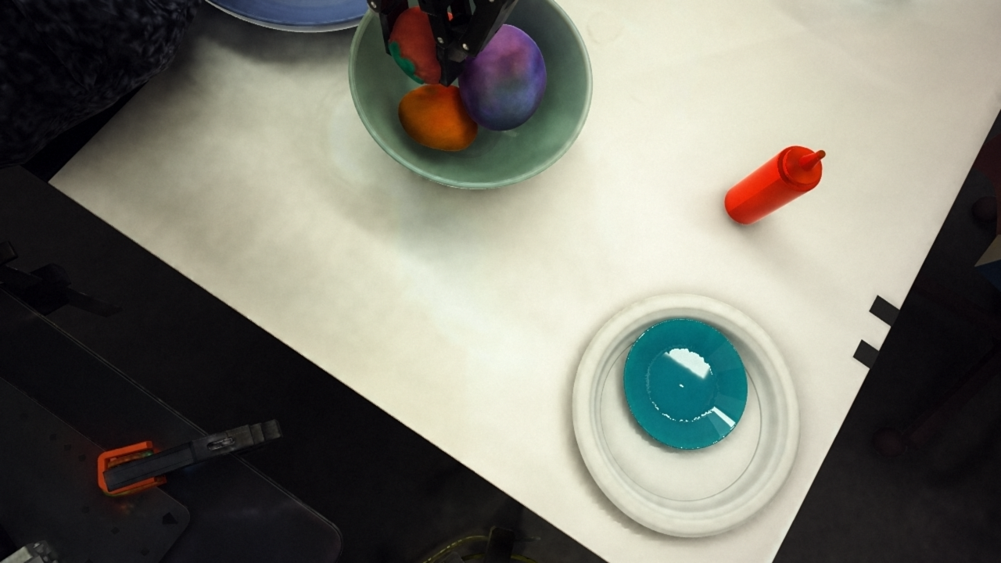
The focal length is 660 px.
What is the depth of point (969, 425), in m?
1.372
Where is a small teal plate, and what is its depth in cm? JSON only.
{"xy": [700, 377], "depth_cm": 50.9}
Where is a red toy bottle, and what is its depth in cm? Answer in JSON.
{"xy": [746, 195], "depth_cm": 51.2}
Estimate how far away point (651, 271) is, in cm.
52.8
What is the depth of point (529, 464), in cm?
48.3
